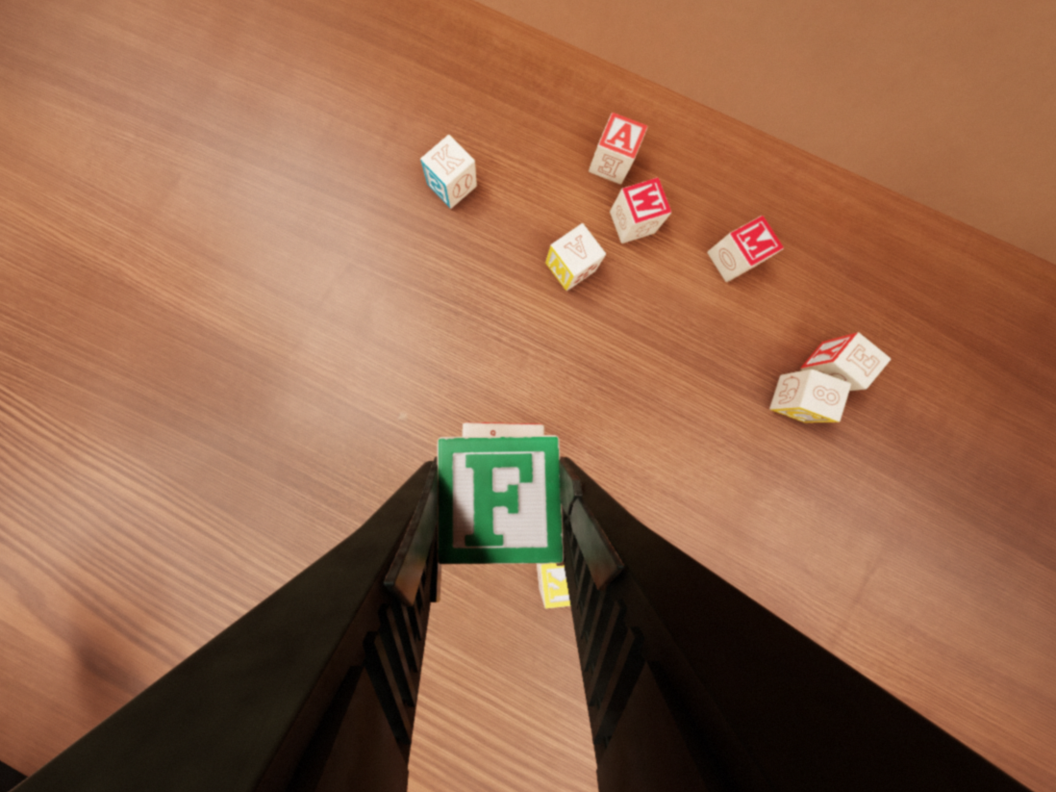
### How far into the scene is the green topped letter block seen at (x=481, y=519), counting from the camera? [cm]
9 cm

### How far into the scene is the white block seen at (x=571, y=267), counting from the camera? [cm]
27 cm

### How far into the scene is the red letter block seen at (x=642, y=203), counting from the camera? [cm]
28 cm

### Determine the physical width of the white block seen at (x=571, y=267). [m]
0.04 m

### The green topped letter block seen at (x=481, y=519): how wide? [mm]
29 mm

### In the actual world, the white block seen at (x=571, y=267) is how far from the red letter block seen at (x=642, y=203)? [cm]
7 cm

